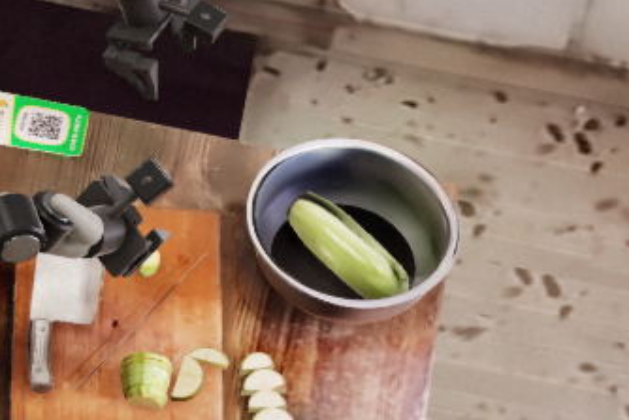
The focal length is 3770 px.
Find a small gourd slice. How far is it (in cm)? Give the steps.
Location: (209, 355)
Opposite edges: (190, 351), (227, 360)
Span in pixels = √((227 − 190)² + (360 − 351)²) = 38 px
Real span ≈ 4.7 cm
Depth = focal length × real span ÷ span in pixels = 3770 × 4.7 ÷ 38 = 466.3 cm
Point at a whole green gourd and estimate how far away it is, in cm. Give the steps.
Location: (385, 277)
Opposite edges: (329, 267), (365, 231)
Span in pixels = √((365 − 329)² + (267 − 231)²) = 51 px
Real span ≈ 6.3 cm
Depth = focal length × real span ÷ span in pixels = 3770 × 6.3 ÷ 51 = 465.7 cm
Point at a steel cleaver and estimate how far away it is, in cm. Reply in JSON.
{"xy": [74, 298], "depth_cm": 460.2}
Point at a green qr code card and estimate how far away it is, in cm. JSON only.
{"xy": [34, 132], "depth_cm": 479.5}
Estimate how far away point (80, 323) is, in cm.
457.7
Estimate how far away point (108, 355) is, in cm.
455.9
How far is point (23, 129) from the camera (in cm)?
479.6
